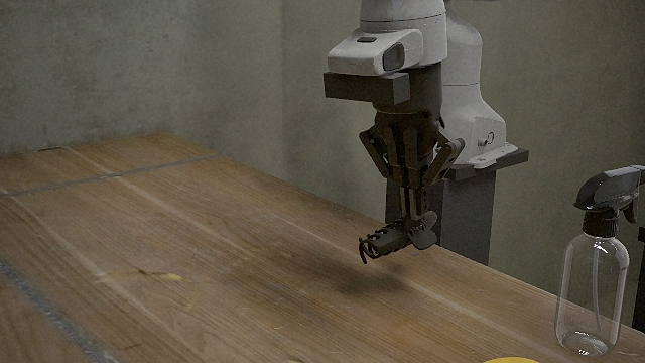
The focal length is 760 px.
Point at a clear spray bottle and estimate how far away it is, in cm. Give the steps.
Position in the image: (590, 259)
Edges: (582, 355), (599, 238)
Span in the image = sqrt((599 - 582)^2 + (355 - 238)^2) = 118 px
Real span ≈ 11.8 cm
Depth = focal length * real span / span in the image = 760 * 11.8 / 118 = 76.0 cm
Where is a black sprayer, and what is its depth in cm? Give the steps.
Position in the image: (597, 196)
Edges: (605, 171), (618, 229)
Span in the image = sqrt((618 - 605)^2 + (229 - 171)^2) = 59 px
Real span ≈ 5.7 cm
Depth = focal length * real span / span in the image = 760 * 5.7 / 59 = 73.4 cm
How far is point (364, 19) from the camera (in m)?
0.755
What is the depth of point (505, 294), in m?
0.869
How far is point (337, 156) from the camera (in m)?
1.868
